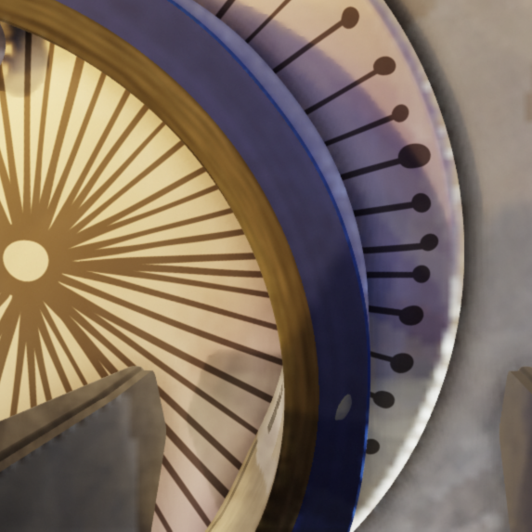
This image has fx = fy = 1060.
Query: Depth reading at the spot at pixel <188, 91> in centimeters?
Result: 9.8 cm.
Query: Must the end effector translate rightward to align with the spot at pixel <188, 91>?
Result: No.
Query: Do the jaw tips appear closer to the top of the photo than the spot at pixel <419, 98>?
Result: No.
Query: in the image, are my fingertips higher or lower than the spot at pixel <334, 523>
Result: Higher.
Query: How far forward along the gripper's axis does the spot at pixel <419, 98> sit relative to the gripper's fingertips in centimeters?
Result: 2.7 cm.
